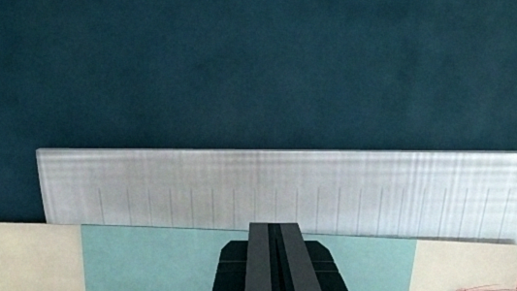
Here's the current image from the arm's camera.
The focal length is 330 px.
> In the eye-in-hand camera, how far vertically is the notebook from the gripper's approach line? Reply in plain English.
Jog 0.3 inches up.
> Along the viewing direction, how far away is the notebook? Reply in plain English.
Close to 4.9 inches.
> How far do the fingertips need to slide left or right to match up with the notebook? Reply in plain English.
1.3 inches to the right.
